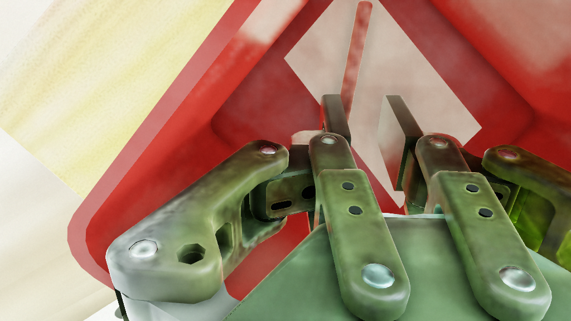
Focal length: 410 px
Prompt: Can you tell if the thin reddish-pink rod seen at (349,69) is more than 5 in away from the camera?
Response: yes

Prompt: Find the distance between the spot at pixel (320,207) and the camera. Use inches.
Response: 4.1 in

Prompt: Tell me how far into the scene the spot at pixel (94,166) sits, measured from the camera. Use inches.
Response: 8.0 in

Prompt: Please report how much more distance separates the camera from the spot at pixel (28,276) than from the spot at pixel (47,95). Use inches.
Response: 49.5 in

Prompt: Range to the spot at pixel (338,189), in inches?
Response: 3.8 in

